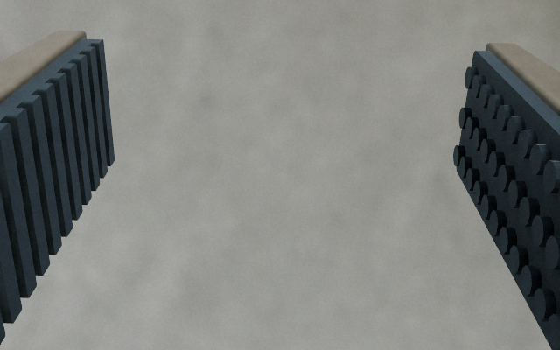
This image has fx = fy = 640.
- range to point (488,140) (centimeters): 8.2
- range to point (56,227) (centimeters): 7.5
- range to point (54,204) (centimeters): 7.5
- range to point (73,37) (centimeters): 9.0
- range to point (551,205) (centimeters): 6.4
